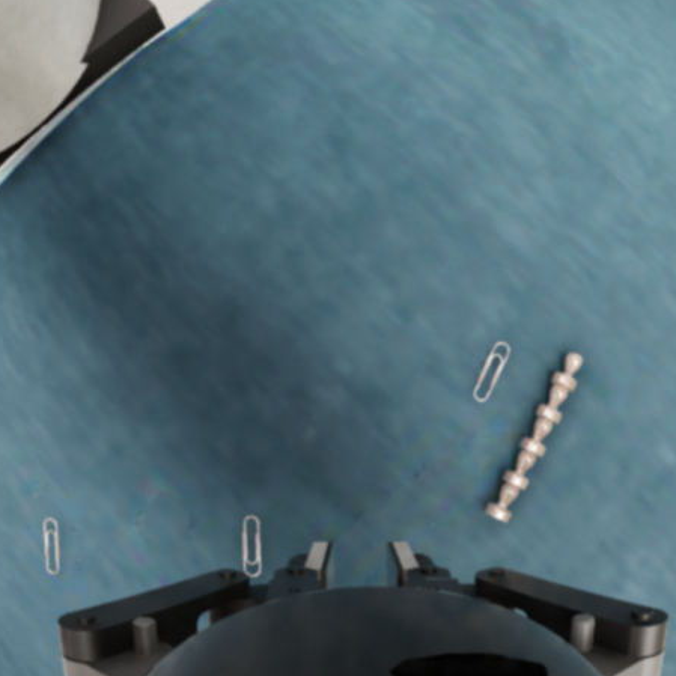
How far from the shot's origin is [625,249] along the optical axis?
0.250m

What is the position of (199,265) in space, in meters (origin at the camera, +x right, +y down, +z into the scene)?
(-0.063, -0.033, 0.254)

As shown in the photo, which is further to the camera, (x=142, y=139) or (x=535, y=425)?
(x=142, y=139)

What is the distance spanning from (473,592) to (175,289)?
18.1cm

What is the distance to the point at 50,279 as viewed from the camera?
25.5 centimetres

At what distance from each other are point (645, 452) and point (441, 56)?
8.69 inches

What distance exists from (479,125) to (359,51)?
7.3 cm

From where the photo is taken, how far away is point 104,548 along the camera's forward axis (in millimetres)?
239

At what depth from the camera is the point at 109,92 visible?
26.6cm

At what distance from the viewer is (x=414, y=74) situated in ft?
0.862

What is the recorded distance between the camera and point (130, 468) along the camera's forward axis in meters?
0.244

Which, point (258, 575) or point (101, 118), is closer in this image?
point (258, 575)

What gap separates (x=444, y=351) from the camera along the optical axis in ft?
0.808

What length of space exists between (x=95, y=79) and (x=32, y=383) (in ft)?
0.537

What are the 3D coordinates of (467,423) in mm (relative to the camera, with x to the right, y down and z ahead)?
(56, 38, 243)

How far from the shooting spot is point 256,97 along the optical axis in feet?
0.863

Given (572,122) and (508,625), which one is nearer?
(508,625)
